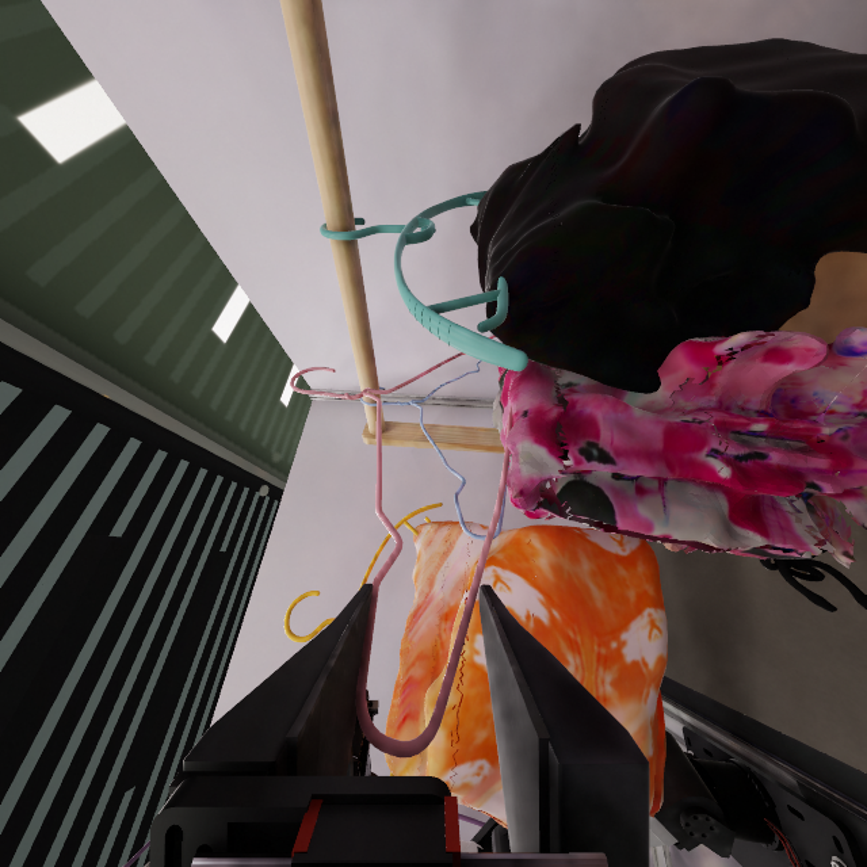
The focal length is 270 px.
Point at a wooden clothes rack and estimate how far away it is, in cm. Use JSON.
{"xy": [304, 35], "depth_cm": 18.8}
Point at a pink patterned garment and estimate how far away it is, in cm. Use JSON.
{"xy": [649, 459], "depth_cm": 17.0}
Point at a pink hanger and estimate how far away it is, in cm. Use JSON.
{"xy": [386, 741], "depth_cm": 9.9}
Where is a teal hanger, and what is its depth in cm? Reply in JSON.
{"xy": [439, 324], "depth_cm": 15.2}
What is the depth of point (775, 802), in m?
0.324
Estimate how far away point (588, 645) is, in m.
0.288
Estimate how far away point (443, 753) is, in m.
0.256
